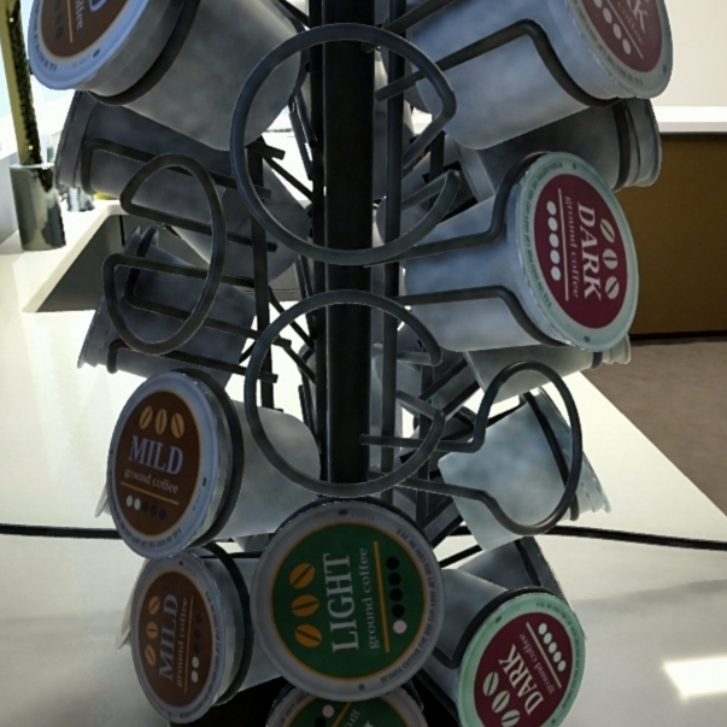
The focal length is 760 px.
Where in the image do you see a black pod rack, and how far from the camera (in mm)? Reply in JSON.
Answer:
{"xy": [327, 22], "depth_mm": 211}

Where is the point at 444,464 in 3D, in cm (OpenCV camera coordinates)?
(2.9, 3.6, 27.0)

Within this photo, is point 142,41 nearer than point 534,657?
Yes

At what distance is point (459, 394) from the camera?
28.1 cm

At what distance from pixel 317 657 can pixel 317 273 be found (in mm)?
132

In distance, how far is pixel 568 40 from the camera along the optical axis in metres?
0.154

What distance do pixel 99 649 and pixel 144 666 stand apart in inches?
4.66

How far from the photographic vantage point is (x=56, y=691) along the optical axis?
0.316m

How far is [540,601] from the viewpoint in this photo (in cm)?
23.1

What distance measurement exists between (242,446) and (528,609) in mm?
103

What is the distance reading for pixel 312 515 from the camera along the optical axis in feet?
0.650

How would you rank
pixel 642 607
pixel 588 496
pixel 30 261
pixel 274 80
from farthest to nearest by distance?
pixel 30 261
pixel 642 607
pixel 588 496
pixel 274 80

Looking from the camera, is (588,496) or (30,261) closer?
(588,496)

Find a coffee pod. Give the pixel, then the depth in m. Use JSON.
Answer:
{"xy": [351, 613], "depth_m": 0.196}

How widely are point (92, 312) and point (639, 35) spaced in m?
0.675

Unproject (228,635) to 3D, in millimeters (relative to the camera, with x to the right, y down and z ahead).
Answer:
(-38, 77, 215)

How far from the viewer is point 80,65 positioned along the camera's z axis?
15.3 centimetres

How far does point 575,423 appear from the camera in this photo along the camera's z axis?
0.756 ft

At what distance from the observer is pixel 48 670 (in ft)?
1.071
